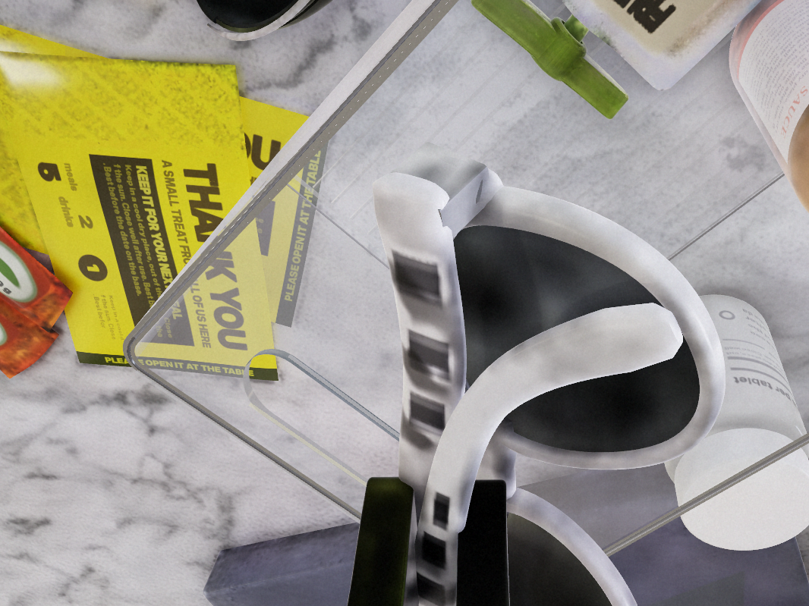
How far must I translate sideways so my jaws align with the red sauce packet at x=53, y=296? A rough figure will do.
Approximately 19 cm left.
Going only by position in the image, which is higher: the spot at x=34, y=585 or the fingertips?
The fingertips are higher in the image.
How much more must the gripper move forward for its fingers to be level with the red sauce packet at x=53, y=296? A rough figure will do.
Roughly 21 cm.
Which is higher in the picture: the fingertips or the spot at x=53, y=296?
The spot at x=53, y=296 is higher in the picture.
